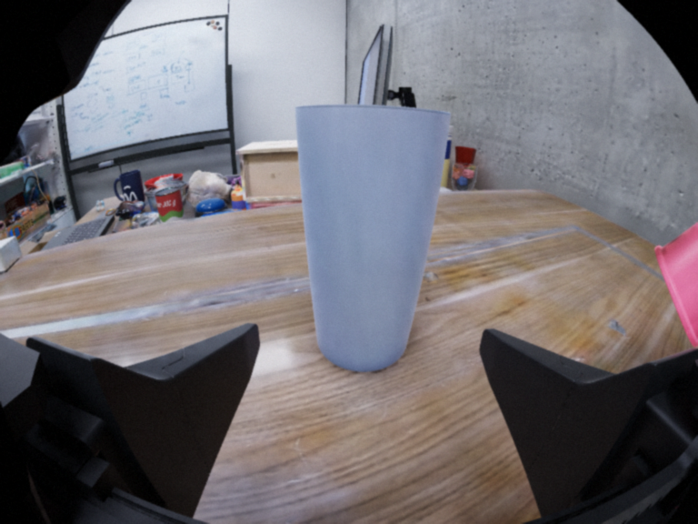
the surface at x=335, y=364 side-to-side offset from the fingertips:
Left by 20 mm
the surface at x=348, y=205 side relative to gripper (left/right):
Left
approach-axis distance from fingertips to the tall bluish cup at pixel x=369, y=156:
36 mm
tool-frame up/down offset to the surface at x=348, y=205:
Up by 47 mm
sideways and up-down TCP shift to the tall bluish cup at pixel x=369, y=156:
Left by 1 mm, up by 70 mm
